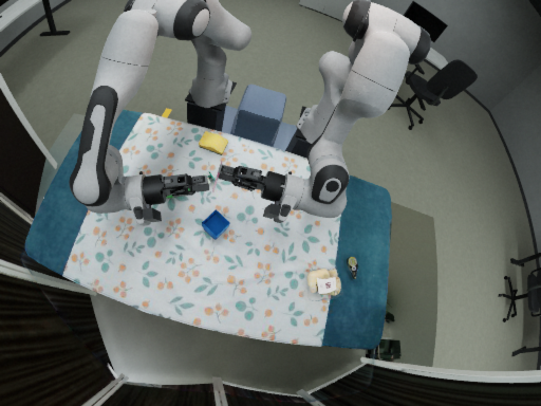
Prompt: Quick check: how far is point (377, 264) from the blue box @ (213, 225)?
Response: 0.624 m

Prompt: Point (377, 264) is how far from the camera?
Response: 0.866 m

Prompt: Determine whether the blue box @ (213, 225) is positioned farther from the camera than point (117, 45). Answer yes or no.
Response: yes

